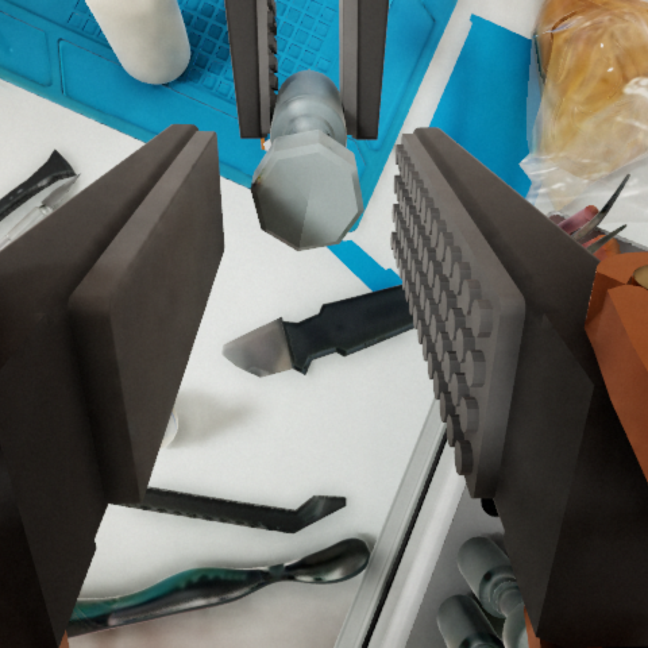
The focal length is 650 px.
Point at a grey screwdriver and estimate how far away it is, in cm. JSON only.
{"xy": [303, 201], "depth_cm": 10.2}
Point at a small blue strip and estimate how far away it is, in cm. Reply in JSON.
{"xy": [362, 270], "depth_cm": 31.6}
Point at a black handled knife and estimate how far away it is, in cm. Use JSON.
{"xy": [324, 331], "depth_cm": 30.9}
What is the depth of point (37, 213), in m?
0.302
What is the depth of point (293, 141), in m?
0.101
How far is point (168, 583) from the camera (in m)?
0.292
